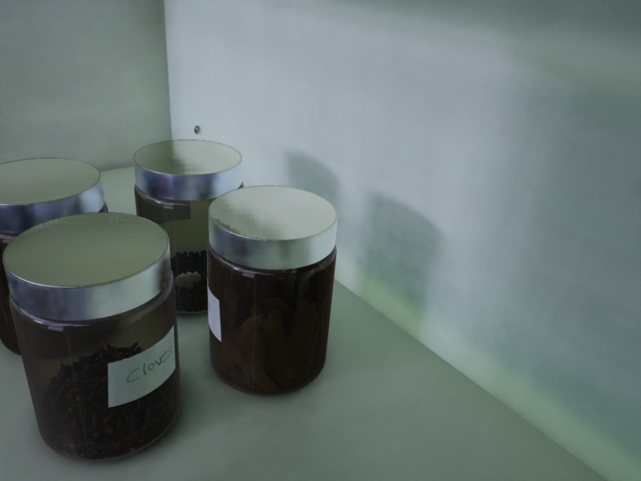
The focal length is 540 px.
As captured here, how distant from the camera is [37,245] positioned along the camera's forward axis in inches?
10.47

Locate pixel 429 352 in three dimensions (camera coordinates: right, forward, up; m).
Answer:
(0.080, 0.396, -0.083)

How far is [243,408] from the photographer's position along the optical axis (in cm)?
33.4

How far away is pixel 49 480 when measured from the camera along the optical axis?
28.1 centimetres

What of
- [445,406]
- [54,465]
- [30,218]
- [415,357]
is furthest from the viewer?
[415,357]

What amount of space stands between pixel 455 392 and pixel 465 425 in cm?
2.9

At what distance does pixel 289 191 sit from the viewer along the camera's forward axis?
0.349m

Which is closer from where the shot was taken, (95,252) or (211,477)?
(95,252)

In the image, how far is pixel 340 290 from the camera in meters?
0.458

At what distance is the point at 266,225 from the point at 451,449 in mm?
172

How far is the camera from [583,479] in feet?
1.006

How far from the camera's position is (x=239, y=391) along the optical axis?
13.65 inches

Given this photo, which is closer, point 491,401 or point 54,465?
point 54,465

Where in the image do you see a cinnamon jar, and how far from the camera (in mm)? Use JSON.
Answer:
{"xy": [256, 325], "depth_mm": 314}

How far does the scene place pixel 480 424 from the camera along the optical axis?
33.7 cm

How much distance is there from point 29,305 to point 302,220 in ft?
0.479

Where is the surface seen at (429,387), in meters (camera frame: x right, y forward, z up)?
(0.074, 0.363, -0.100)

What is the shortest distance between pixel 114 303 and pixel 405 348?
22.3cm
